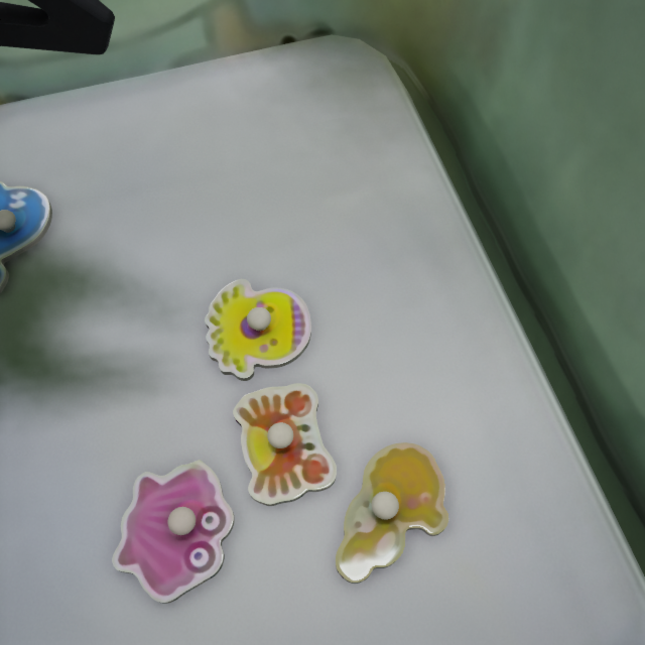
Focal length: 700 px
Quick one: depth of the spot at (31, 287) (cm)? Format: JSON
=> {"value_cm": 39.6}
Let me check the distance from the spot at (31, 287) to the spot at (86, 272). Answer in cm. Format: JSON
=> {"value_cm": 3.1}
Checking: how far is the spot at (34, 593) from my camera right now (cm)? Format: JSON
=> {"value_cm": 32.2}
